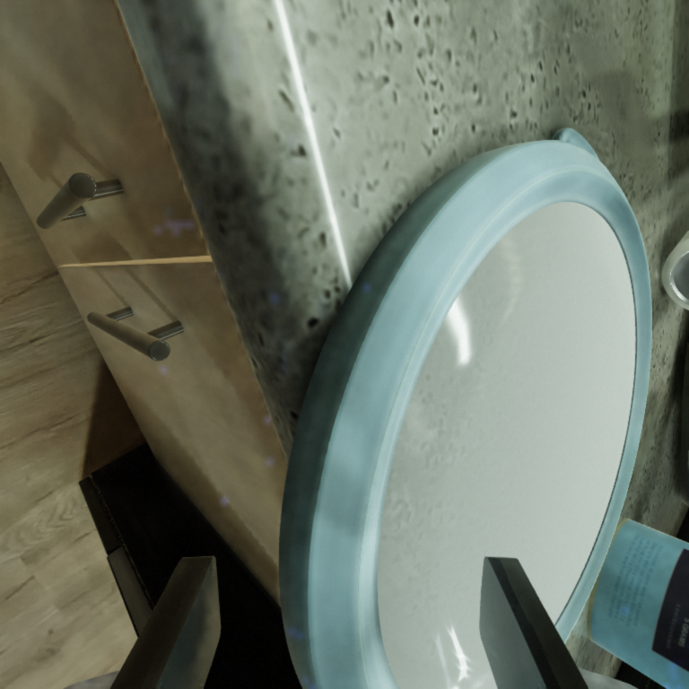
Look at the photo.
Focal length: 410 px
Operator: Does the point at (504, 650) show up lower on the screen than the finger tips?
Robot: Yep
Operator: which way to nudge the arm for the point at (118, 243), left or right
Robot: left
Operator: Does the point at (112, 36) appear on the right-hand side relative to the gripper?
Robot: Nope
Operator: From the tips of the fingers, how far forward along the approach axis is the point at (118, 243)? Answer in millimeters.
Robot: 223
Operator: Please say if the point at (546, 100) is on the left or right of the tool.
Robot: right
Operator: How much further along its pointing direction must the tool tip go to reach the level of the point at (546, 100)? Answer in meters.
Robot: 0.07
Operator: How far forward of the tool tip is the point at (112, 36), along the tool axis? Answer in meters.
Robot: 0.10
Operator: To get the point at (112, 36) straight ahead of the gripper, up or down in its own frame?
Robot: up
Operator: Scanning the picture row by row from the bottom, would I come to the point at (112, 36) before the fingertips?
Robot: Nope
